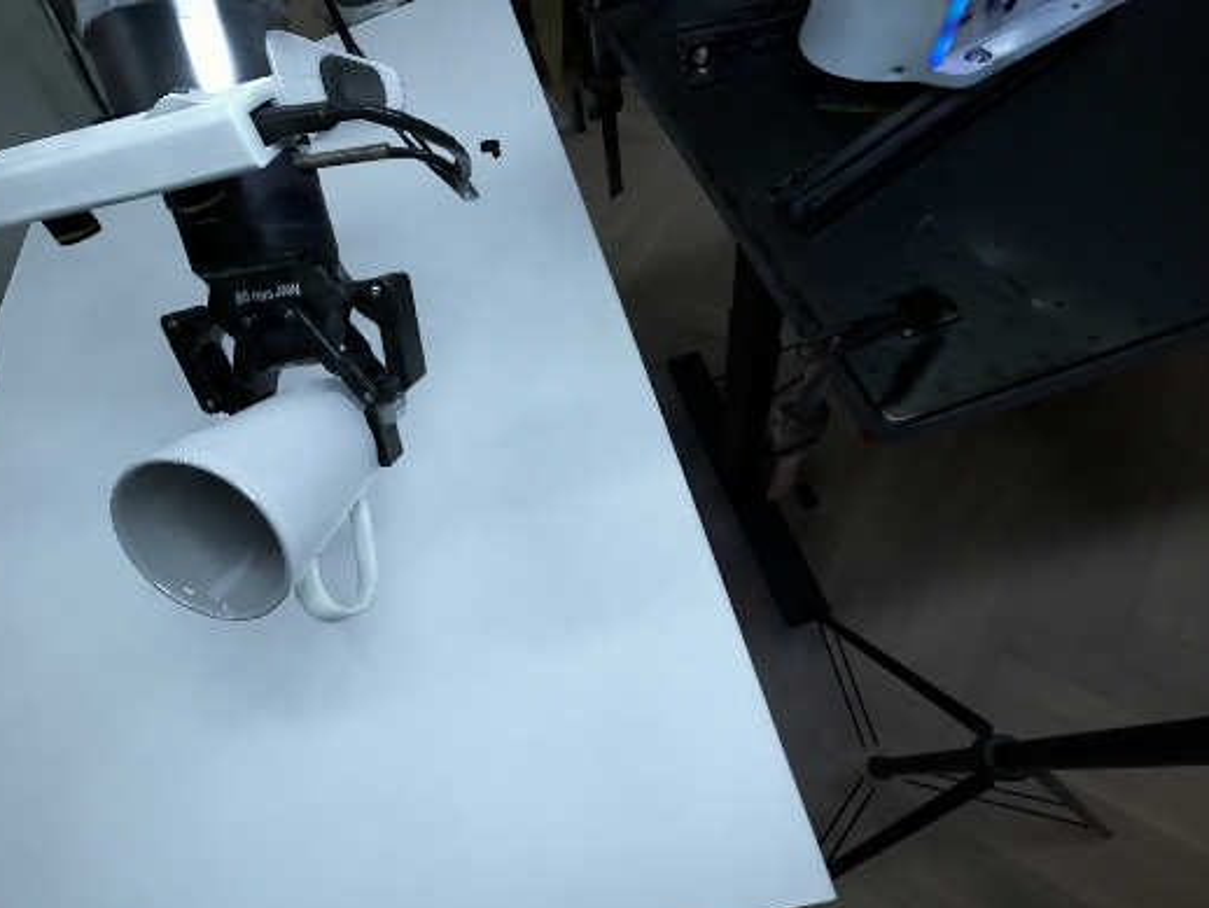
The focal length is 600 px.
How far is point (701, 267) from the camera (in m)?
1.49
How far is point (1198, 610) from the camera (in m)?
0.94
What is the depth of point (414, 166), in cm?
73.9
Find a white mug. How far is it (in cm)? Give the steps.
Position in the image: (206, 540)
Edge pixels: (112, 496), (368, 501)
Apparent size = √((368 - 112)² + (501 - 496)²) = 256 px
True size ≈ 12.4 cm
Distance from the camera = focal length × true size / apparent size = 600 × 12.4 / 256 = 29.1 cm
